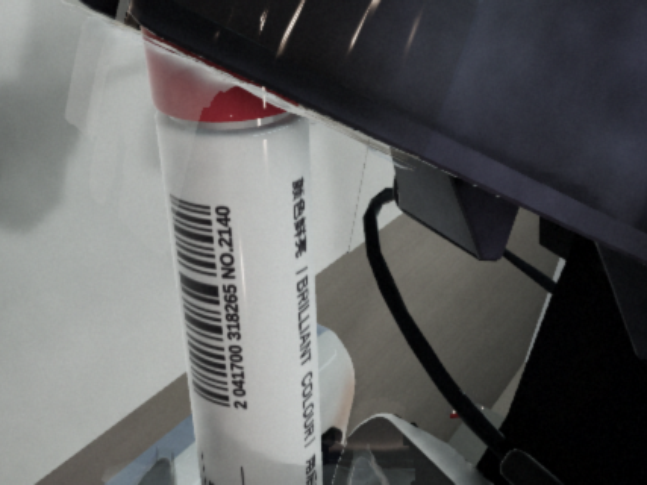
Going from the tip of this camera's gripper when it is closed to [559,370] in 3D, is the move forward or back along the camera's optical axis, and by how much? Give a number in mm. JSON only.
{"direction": "forward", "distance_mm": 44}

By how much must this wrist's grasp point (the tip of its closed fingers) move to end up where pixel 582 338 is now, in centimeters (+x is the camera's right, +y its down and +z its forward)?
(5.6, -1.5, 4.0)

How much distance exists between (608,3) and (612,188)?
0.020 metres

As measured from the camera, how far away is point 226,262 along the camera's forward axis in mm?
78

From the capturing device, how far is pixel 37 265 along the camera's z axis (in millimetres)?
230

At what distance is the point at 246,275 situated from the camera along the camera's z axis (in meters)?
0.079

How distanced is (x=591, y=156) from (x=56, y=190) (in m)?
0.173

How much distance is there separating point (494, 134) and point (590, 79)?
12mm

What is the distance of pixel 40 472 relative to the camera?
0.269 m

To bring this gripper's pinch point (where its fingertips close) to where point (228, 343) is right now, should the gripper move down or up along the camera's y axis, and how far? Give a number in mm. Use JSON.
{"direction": "up", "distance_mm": 22}

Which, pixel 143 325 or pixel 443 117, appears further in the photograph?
pixel 143 325

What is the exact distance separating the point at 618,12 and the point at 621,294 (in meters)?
0.033

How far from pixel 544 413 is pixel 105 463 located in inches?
67.44

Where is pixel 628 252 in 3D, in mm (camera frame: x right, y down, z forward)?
(29, 1, 78)

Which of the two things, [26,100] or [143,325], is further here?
[143,325]

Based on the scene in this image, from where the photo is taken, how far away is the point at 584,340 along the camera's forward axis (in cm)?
14.9

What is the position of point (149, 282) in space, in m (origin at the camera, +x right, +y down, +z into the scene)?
(-0.060, 0.014, 0.280)

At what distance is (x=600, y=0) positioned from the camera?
0.079 metres

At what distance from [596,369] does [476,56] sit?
88 mm

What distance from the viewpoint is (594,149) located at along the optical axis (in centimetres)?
8.5

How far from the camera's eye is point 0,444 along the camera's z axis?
0.246 meters

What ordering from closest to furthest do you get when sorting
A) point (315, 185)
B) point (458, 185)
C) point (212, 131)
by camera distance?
point (212, 131), point (458, 185), point (315, 185)

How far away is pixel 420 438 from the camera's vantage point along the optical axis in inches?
5.95

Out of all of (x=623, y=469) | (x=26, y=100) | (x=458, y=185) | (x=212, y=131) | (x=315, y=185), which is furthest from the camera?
(x=315, y=185)

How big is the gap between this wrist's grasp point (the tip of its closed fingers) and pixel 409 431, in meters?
0.050

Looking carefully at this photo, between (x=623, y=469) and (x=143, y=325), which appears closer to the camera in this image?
(x=623, y=469)

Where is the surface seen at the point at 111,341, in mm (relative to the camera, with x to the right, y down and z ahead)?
(-71, 33, 275)
